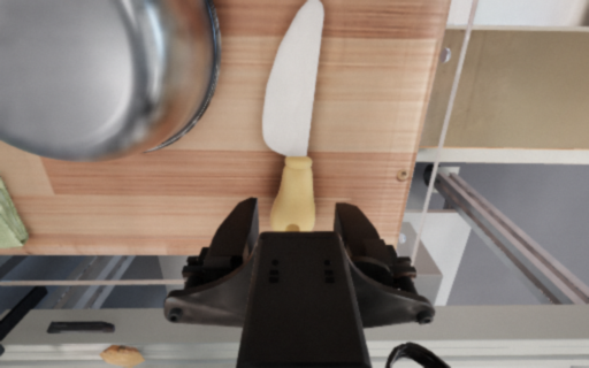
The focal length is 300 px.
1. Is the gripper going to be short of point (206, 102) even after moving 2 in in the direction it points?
No.
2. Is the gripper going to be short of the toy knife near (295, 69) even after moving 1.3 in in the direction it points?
No.
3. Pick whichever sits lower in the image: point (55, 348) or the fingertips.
Point (55, 348).
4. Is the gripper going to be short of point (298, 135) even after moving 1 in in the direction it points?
No.
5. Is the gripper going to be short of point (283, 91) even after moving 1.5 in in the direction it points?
No.
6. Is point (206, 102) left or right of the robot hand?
left
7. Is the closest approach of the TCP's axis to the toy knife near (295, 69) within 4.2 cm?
No.
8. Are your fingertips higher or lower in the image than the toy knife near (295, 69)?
Lower.
